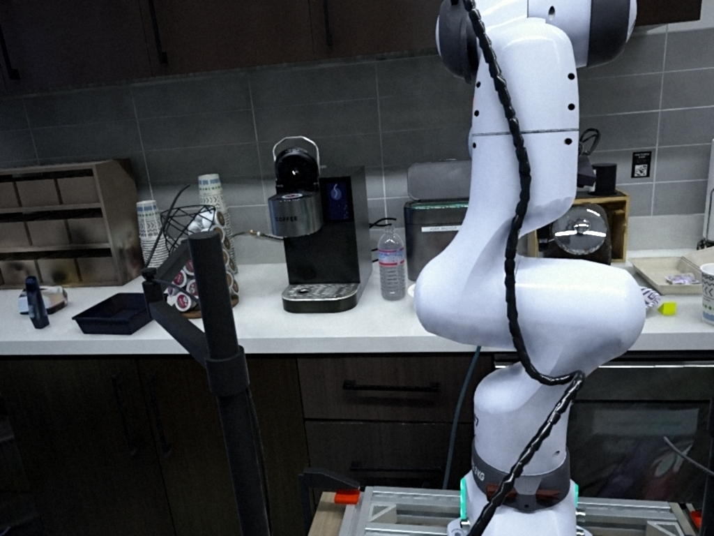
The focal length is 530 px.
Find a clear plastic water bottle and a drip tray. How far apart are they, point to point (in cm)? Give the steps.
Clear plastic water bottle: pixel (387, 269), depth ~ 135.0 cm
Drip tray: pixel (345, 299), depth ~ 132.8 cm
Gap across the image ~ 13.2 cm
Depth gap = 135.0 - 132.8 = 2.2 cm
Straight-line distance = sqrt(gap across the image**2 + depth gap**2) = sqrt(13.2**2 + 2.2**2) = 13.4 cm
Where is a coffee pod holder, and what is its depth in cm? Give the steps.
Position in the image: (195, 220)
Opposite edges: (164, 236), (212, 205)
Size in pixels = sqrt((212 - 164)**2 + (236 - 205)**2) = 57 px
Actual size ~ 14.8 cm
Distance from the camera = focal length * actual size / size in pixels = 530 * 14.8 / 57 = 137.6 cm
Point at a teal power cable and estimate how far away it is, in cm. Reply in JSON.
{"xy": [455, 418], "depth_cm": 113.6}
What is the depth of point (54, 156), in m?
1.841
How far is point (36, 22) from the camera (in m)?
1.383
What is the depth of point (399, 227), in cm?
172.9
